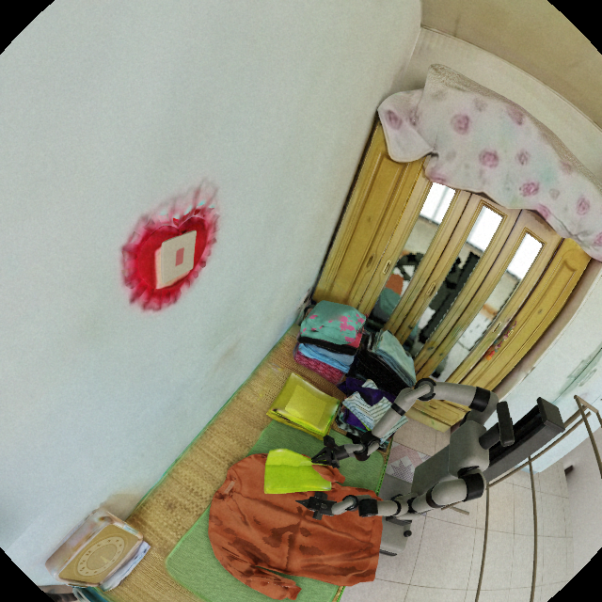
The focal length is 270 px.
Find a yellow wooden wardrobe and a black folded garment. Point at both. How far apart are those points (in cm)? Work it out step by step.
Yellow wooden wardrobe: pixel (356, 235), depth ≈ 147.9 cm
Black folded garment: pixel (332, 345), depth ≈ 140.9 cm
Gap in the image plane ≈ 63.1 cm
Depth gap = 147.9 − 140.9 = 7.0 cm
Distance = √(gap in the image plane² + depth gap²) = √(63.1² + 7.0²) = 63.5 cm
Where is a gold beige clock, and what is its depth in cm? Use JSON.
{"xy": [110, 529], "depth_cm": 41.3}
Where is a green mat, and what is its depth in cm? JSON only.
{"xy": [193, 555], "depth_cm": 58.2}
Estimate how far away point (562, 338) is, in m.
1.08
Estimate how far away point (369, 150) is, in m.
1.25
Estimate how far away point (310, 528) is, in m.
0.79
